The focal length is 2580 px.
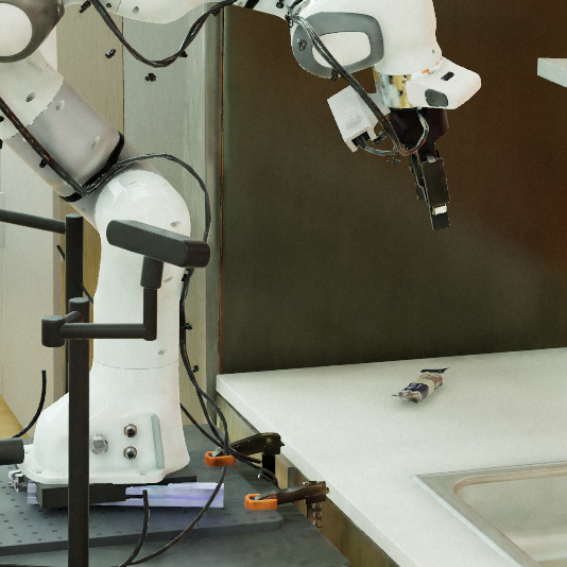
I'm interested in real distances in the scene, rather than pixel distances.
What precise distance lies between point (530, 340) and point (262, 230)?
19.62 inches

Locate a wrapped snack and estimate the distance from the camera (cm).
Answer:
(429, 379), 389.4 cm

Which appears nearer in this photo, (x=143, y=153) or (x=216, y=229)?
(x=216, y=229)

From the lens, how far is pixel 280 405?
3822 mm

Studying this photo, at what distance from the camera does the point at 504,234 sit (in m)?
4.06

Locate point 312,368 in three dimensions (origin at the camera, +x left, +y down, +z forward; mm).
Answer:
(-45, 133, 4004)

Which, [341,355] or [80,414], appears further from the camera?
[341,355]

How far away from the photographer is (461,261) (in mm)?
4048

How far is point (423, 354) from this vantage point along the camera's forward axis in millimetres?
4067

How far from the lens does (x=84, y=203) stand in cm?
329.2

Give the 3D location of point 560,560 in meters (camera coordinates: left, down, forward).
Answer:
(-0.379, 0.379, 3.536)

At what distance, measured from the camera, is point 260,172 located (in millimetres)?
3902

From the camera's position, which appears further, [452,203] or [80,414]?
[452,203]

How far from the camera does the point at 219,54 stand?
3.83 meters

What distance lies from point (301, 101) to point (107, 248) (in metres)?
0.75

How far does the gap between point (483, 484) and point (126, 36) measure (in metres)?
1.12

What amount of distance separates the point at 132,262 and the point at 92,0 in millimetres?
334

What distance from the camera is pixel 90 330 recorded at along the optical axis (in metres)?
2.90
